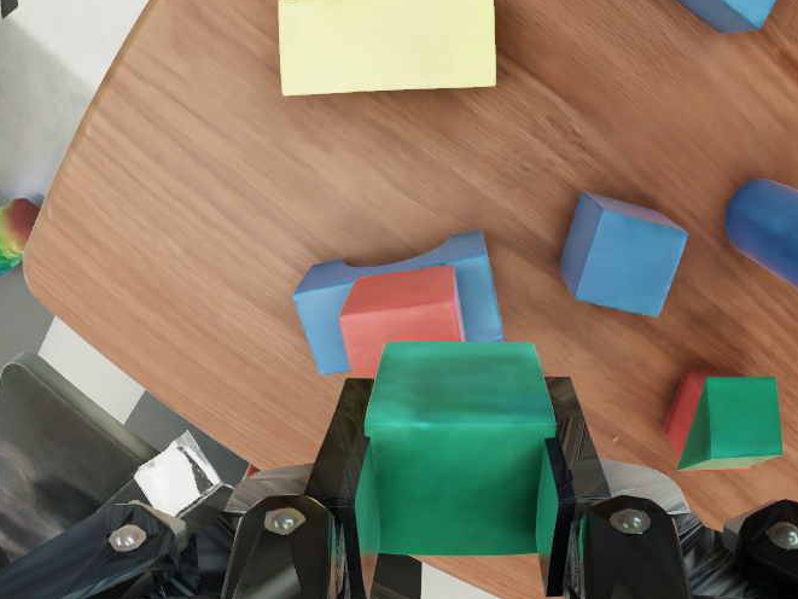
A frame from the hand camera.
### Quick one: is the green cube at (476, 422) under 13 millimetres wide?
no

